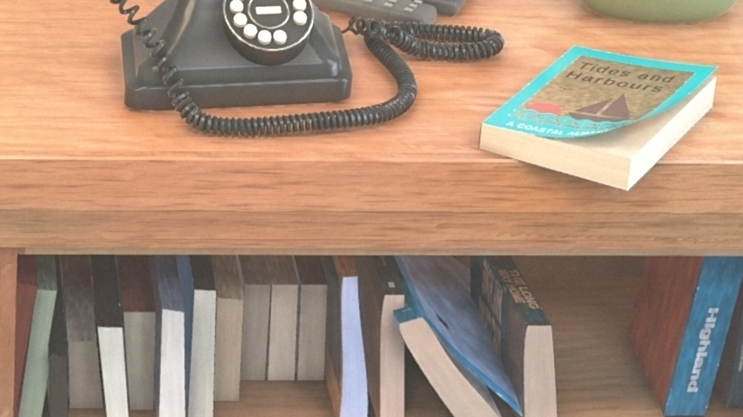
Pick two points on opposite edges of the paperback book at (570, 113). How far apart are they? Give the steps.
Physical size ≈ 15.8 cm
Edges: (504, 104), (687, 131)
Size in the image = √((687 − 504)² + (131 − 104)²) = 185 px
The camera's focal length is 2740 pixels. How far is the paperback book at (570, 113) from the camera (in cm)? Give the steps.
Distance = focal length × physical size / size in the image = 2740 × 15.8 / 185 = 234.0 cm
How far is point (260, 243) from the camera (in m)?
2.264
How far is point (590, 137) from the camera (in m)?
2.230
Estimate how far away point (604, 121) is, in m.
2.248
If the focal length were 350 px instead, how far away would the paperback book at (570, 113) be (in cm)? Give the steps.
Distance = focal length × physical size / size in the image = 350 × 15.8 / 185 = 29.9 cm
